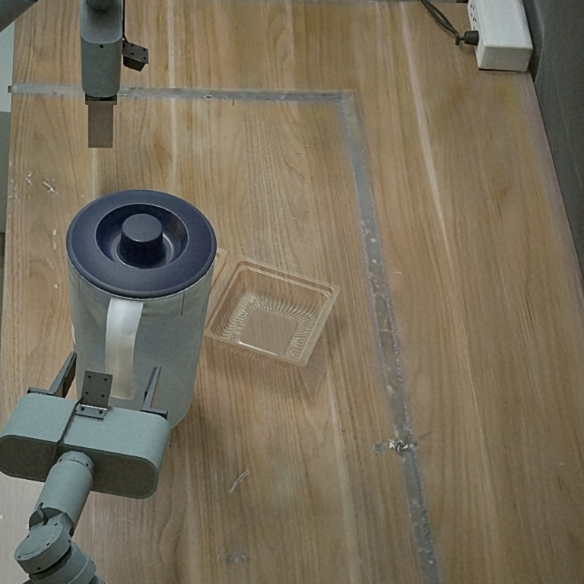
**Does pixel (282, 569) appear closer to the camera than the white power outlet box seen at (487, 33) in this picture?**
Yes.

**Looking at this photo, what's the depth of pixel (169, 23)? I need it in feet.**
8.5

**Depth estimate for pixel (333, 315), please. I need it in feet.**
7.4

